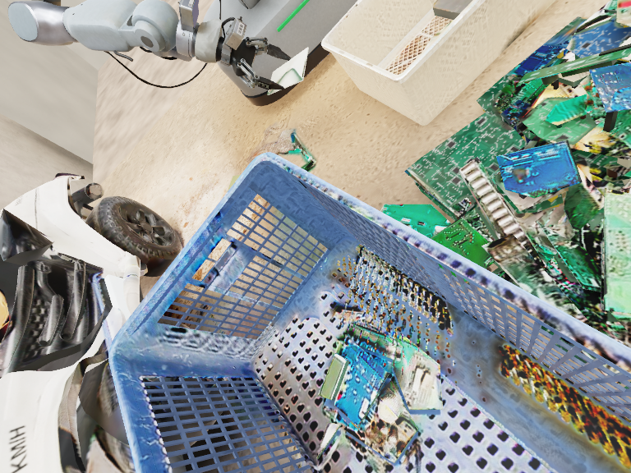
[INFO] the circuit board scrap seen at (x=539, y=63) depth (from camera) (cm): 60.9
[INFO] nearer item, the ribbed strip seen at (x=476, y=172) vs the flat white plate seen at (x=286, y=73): ribbed strip
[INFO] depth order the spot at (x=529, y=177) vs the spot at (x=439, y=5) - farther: spot at (x=439, y=5)
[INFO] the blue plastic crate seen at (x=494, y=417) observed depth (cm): 46.1
